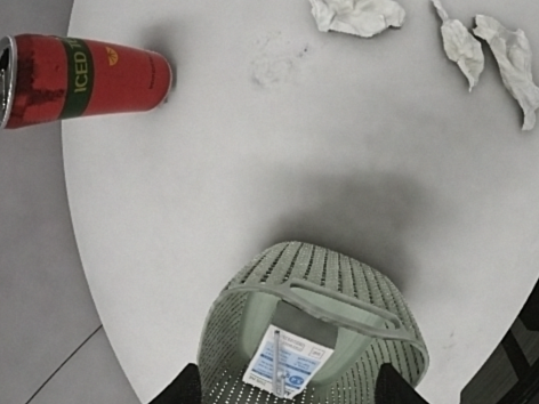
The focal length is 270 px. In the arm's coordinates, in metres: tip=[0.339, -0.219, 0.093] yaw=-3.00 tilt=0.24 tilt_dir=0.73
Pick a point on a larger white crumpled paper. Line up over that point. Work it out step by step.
Larger white crumpled paper: pixel (516, 77)
Going straight down, the gripper lands at: (317, 259)
Error right in the image ≈ 0.148 m
Error up in the image ≈ 0.171 m
Image right, in the arm's axes = (cos(yaw), sin(yaw)) = (cos(-3.00), sin(-3.00)) = (-0.990, -0.141)
Image up, in the arm's axes = (-sin(yaw), cos(yaw)) = (0.141, -0.990)
Move = error right × image right + error up × image up = 0.148 × (-0.990, -0.141) + 0.171 × (0.141, -0.990) = (-0.122, -0.190) m
Target = tip + move = (0.339, -0.219) + (-0.122, -0.190) = (0.217, -0.409) m
Length of the move = √((-0.122)² + (-0.190)²) = 0.226 m
Lined up before the move (within 0.02 m)? 0.226 ≥ 0.02, so no
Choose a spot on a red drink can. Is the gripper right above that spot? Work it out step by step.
Red drink can: pixel (74, 78)
Going straight down, the gripper lands at: (317, 259)
Error right in the image ≈ -0.128 m
Error up in the image ≈ 0.154 m
Image right, in the arm's axes = (cos(yaw), sin(yaw)) = (cos(-3.00), sin(-3.00)) = (-0.990, -0.141)
Image up, in the arm's axes = (-sin(yaw), cos(yaw)) = (0.141, -0.990)
Move = error right × image right + error up × image up = -0.128 × (-0.990, -0.141) + 0.154 × (0.141, -0.990) = (0.148, -0.134) m
Target = tip + move = (0.339, -0.219) + (0.148, -0.134) = (0.487, -0.353) m
Length of the move = √(0.148² + (-0.134)²) = 0.200 m
Lined up (within 0.02 m)? 0.200 ≥ 0.02, so no
